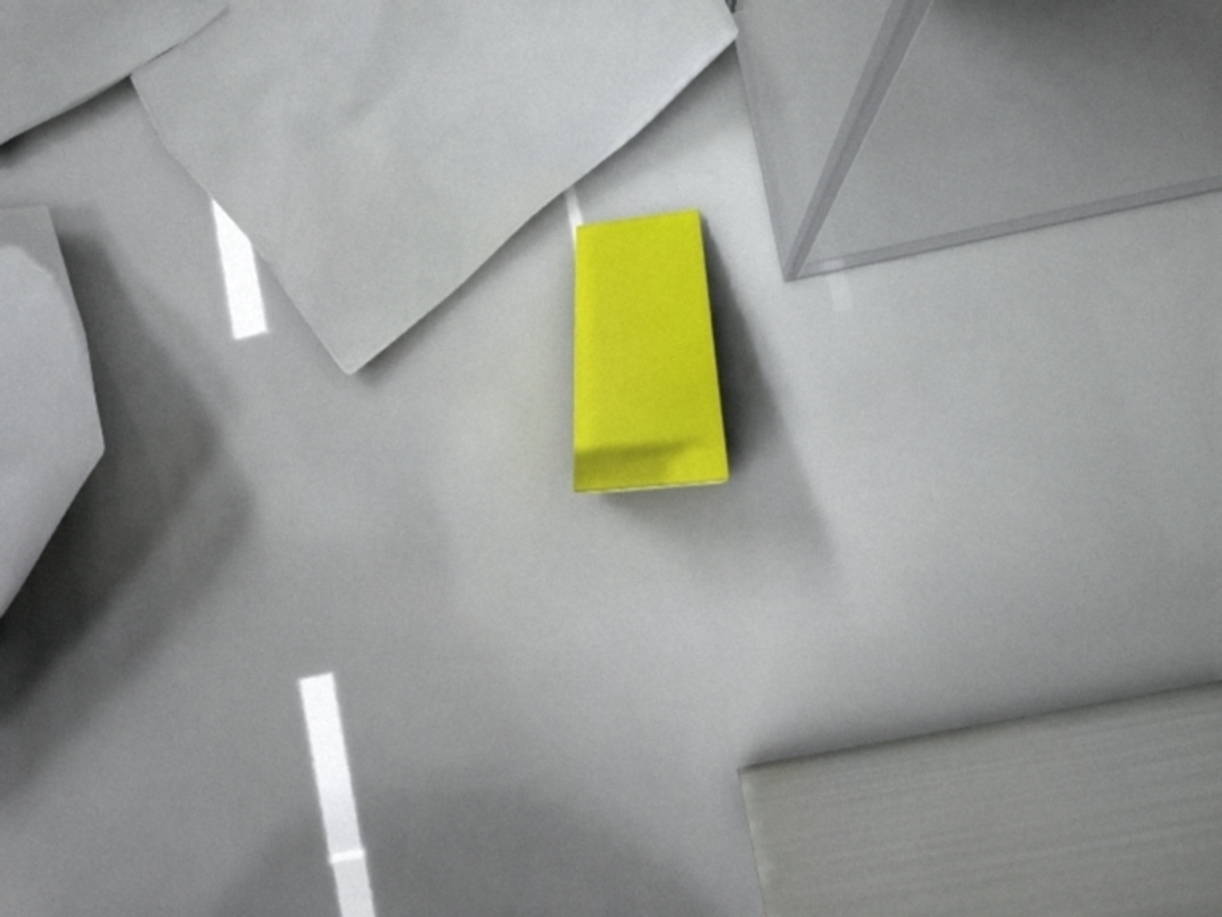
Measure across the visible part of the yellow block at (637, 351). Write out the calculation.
Real size ≈ 2.9 cm
Edge pixels: (574, 357), (714, 345)
Apparent size = √((714 − 574)² + (357 − 345)²) = 141 px
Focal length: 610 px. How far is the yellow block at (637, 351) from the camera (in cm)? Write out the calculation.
Distance from the camera = focal length × real size / apparent size = 610 × 2.9 / 141 = 12.5 cm
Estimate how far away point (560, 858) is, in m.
0.139
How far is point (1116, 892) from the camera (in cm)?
7.6
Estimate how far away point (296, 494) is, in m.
0.153
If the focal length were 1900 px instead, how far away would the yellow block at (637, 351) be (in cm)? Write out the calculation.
Distance from the camera = focal length × real size / apparent size = 1900 × 2.9 / 141 = 39.1 cm
